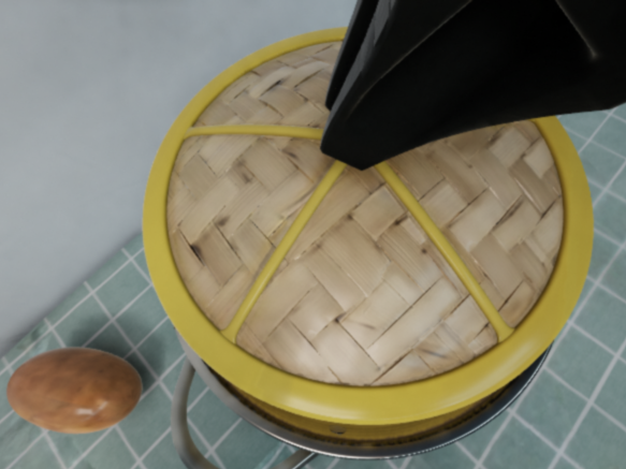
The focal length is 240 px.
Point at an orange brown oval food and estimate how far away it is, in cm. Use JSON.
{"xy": [84, 389], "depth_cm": 17.3}
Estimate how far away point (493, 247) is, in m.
0.10
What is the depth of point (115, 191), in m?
0.23
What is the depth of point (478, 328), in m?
0.10
